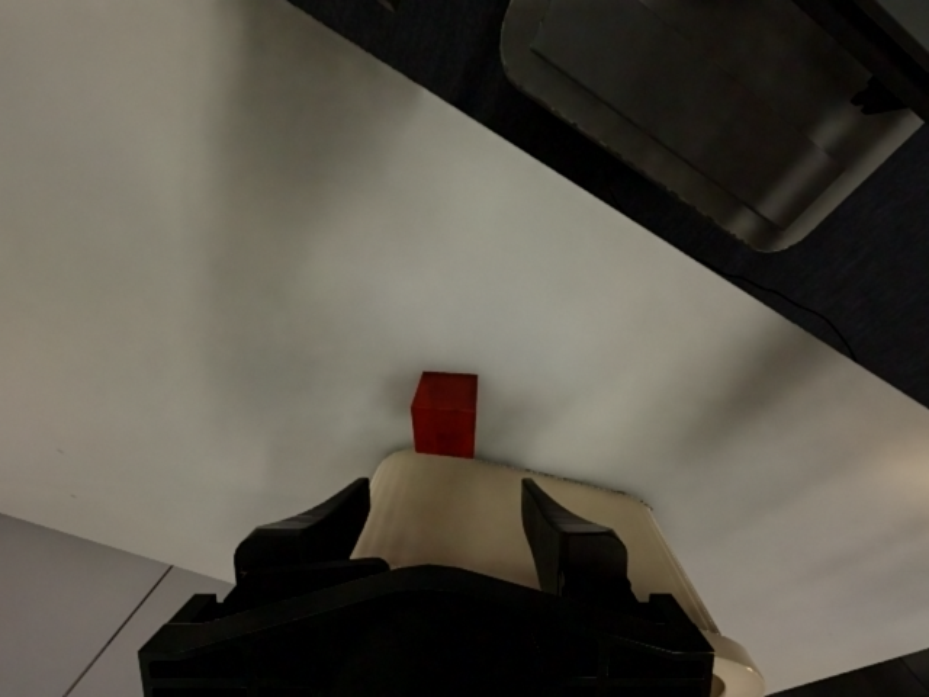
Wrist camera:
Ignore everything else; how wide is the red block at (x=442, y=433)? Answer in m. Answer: about 0.049 m
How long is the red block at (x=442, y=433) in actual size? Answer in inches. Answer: about 2.7 in
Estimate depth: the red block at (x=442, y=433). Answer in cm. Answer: about 23.9 cm
